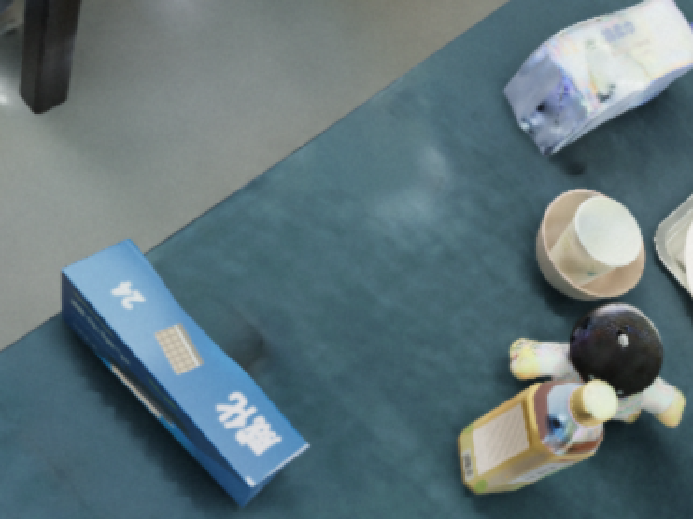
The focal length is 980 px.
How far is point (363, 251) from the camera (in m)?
0.95
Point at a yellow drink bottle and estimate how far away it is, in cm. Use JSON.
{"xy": [484, 448], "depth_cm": 84.2}
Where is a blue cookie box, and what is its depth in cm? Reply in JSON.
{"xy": [183, 363], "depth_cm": 73.5}
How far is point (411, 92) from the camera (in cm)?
106.0
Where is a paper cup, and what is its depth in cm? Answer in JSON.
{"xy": [602, 228], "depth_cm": 102.6}
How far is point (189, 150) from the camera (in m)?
1.74
